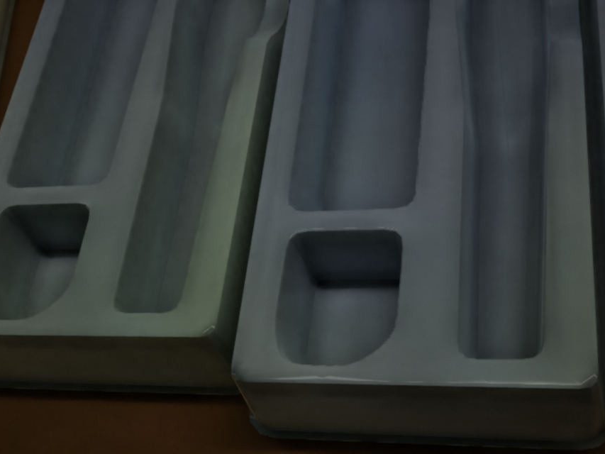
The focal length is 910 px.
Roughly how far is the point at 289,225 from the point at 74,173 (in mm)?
118

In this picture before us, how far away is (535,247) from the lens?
11.26 inches

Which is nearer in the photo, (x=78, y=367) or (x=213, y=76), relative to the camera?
(x=78, y=367)

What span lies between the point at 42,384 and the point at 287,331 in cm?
9.8

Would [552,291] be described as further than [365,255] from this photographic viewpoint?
No

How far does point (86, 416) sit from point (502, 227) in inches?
5.97

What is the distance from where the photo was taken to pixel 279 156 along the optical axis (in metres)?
0.297

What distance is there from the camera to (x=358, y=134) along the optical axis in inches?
13.16

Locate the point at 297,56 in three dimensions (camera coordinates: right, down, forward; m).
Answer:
(-0.002, -0.059, 0.318)

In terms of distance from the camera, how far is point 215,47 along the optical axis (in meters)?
0.368

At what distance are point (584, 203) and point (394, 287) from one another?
6.6 centimetres

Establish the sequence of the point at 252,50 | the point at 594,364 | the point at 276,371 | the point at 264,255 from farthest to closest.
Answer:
1. the point at 252,50
2. the point at 264,255
3. the point at 276,371
4. the point at 594,364

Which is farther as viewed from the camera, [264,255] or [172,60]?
[172,60]

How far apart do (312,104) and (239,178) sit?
0.042 meters

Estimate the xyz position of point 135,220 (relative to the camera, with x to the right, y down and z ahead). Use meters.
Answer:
(-0.055, -0.002, 0.300)

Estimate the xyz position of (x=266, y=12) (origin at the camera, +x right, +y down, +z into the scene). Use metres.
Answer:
(-0.014, -0.083, 0.354)

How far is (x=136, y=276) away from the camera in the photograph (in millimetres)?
299

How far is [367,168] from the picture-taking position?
1.068 feet

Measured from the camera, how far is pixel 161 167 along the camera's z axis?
1.051 feet

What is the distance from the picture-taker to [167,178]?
0.324m

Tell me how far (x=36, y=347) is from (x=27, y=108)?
0.097 meters

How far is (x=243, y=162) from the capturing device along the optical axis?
0.300 meters

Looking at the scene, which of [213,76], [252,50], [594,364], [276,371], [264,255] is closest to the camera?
[594,364]
